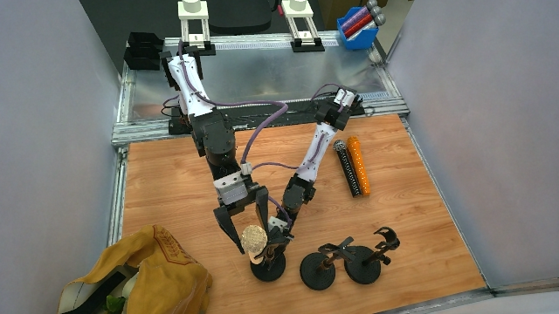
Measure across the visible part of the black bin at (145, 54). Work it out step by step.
Physical span ≈ 9.7 cm
Opposite edges: (142, 47), (142, 69)
Span in pixels = 69 − 47 = 22 px
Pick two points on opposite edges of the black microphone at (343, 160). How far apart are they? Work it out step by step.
Physical span ≈ 23.4 cm
Opposite edges: (337, 139), (356, 197)
Span in pixels = √((356 − 337)² + (197 − 139)²) = 61 px
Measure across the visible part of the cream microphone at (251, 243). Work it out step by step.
Physical span ≈ 4.6 cm
Opposite edges: (240, 241), (264, 246)
Span in pixels = √((264 − 240)² + (246 − 241)²) = 25 px
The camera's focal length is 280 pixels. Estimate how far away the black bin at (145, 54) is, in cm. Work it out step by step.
Distance from the camera = focal length × physical span ÷ span in pixels = 280 × 9.7 ÷ 22 = 123.5 cm
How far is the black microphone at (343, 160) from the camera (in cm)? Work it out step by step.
Distance from the camera = focal length × physical span ÷ span in pixels = 280 × 23.4 ÷ 61 = 107.4 cm
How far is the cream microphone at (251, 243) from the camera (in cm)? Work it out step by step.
Distance from the camera = focal length × physical span ÷ span in pixels = 280 × 4.6 ÷ 25 = 51.5 cm
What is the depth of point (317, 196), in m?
1.001
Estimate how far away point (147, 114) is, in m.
1.124
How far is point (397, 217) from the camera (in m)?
0.984
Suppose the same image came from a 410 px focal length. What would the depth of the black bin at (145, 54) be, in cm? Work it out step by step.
Distance from the camera = focal length × physical span ÷ span in pixels = 410 × 9.7 ÷ 22 = 180.8 cm
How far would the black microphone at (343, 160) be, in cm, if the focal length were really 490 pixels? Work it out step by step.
Distance from the camera = focal length × physical span ÷ span in pixels = 490 × 23.4 ÷ 61 = 188.0 cm
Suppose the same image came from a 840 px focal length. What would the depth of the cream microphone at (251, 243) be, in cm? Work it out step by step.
Distance from the camera = focal length × physical span ÷ span in pixels = 840 × 4.6 ÷ 25 = 154.6 cm
